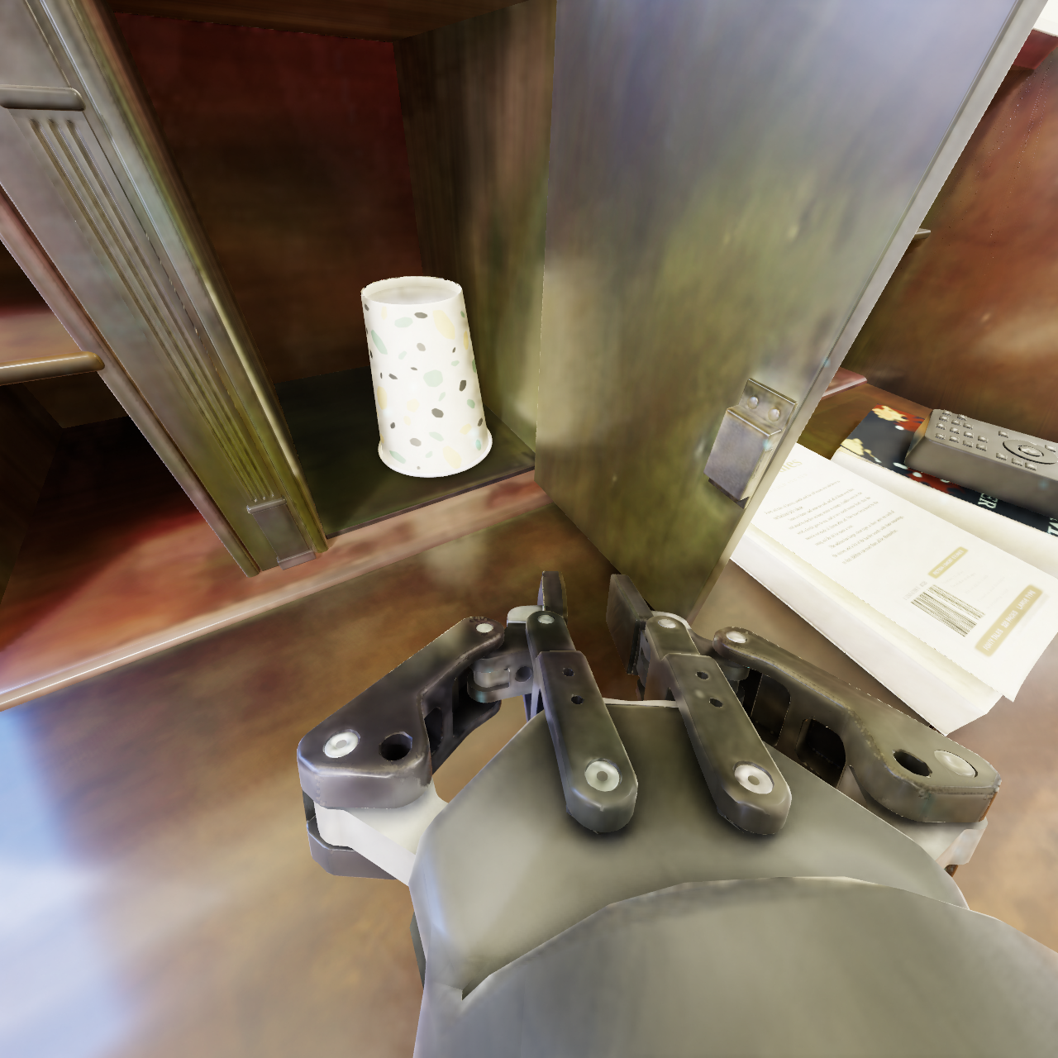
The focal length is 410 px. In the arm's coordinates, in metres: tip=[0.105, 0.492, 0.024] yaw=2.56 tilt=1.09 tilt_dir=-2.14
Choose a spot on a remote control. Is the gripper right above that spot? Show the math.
Remote control: pixel (974, 465)
Where the gripper would land: (569, 661)
Error right in the picture ≈ 0.261 m
Error up in the picture ≈ 0.116 m
Picture right, in the arm's axes = (cos(yaw), sin(yaw)) = (cos(2.56), sin(2.56)) = (-0.836, 0.549)
Picture up, in the arm's axes = (-sin(yaw), cos(yaw)) = (-0.549, -0.836)
Move = error right × picture right + error up × picture up = 0.261 × (-0.836, 0.549) + 0.116 × (-0.549, -0.836) = (-0.282, 0.046) m
Goal = tip + move = (0.105, 0.492) + (-0.282, 0.046) = (-0.177, 0.538) m
Distance to move = √((-0.282)² + 0.046²) = 0.286 m
Lined up (within 0.02 m)? 0.286 ≥ 0.02, so no
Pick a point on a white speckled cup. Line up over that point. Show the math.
White speckled cup: pixel (411, 393)
Where the gripper would land: (569, 661)
Error right in the picture ≈ -0.099 m
Error up in the picture ≈ 0.145 m
Picture right, in the arm's axes = (cos(yaw), sin(yaw)) = (cos(2.56), sin(2.56)) = (-0.836, 0.549)
Picture up, in the arm's axes = (-sin(yaw), cos(yaw)) = (-0.549, -0.836)
Move = error right × picture right + error up × picture up = -0.099 × (-0.836, 0.549) + 0.145 × (-0.549, -0.836) = (0.003, -0.176) m
Goal = tip + move = (0.105, 0.492) + (0.003, -0.176) = (0.108, 0.316) m
Distance to move = √(0.003² + (-0.176)²) = 0.176 m
Lined up already (within 0.02 m)? 0.176 ≥ 0.02, so no
